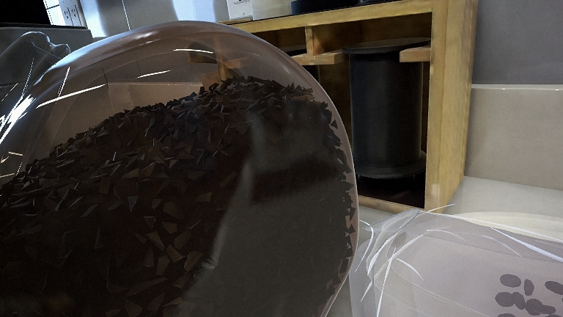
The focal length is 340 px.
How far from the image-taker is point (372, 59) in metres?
0.318

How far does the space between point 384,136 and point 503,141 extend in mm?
139

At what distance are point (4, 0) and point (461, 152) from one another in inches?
31.30

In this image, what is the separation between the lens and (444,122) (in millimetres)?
296

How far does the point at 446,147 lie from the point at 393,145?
0.159 feet

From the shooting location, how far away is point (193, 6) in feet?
2.021

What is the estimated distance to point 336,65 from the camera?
448 millimetres

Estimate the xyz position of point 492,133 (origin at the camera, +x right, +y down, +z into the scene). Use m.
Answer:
(0.228, -0.027, 0.373)

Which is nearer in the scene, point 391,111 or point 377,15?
point 377,15

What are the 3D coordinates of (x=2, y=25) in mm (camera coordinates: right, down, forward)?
(-244, -117, 302)

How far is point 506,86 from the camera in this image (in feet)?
1.177

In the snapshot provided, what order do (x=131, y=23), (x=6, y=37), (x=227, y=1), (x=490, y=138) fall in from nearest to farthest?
(x=6, y=37)
(x=490, y=138)
(x=227, y=1)
(x=131, y=23)

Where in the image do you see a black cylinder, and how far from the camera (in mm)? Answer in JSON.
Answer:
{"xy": [385, 115], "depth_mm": 332}

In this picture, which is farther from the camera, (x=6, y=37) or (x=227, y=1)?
(x=227, y=1)

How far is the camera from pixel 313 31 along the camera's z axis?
0.336 metres

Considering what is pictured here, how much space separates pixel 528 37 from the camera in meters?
0.342

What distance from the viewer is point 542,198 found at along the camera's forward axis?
343 mm

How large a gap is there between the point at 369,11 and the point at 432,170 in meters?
0.149
